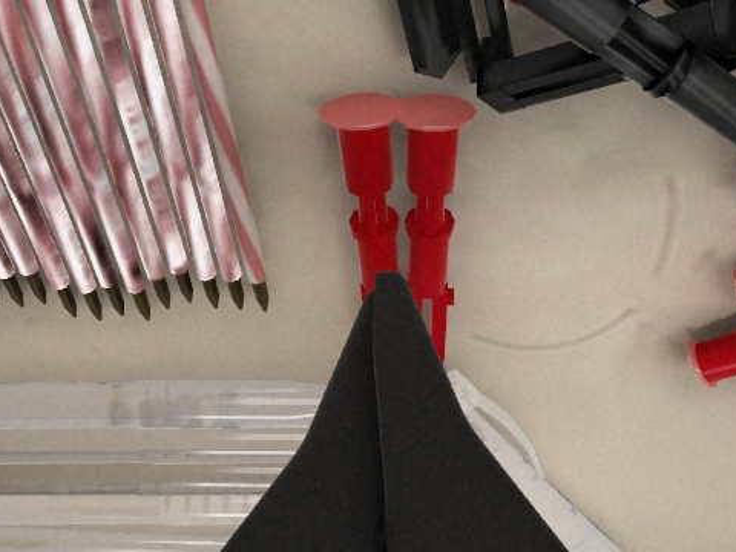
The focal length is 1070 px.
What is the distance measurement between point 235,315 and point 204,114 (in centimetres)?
4.2

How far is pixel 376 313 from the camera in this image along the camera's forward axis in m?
0.11

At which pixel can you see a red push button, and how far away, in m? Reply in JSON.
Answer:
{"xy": [433, 134], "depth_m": 0.139}

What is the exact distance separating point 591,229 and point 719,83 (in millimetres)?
50

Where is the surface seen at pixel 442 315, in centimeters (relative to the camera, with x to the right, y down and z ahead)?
(1.2, 0.6, 16.8)

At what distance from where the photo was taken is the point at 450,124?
0.454ft

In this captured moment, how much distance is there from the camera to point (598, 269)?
0.17 m

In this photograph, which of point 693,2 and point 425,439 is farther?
point 693,2

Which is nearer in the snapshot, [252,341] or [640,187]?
[640,187]

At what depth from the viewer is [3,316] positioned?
0.585 feet

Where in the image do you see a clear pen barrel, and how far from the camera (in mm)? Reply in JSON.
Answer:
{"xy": [17, 396], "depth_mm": 183}

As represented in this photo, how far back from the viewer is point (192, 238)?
15.9cm

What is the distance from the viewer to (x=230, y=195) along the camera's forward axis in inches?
6.02

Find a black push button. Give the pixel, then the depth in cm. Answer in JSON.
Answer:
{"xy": [715, 98], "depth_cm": 11.4}

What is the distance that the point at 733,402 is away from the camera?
0.19 meters

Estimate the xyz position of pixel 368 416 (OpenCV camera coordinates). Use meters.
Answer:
(0.000, 0.013, 0.100)

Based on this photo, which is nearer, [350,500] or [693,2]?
[350,500]

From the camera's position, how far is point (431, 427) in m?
0.09

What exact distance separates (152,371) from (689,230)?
94mm

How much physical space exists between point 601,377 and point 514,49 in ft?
0.25
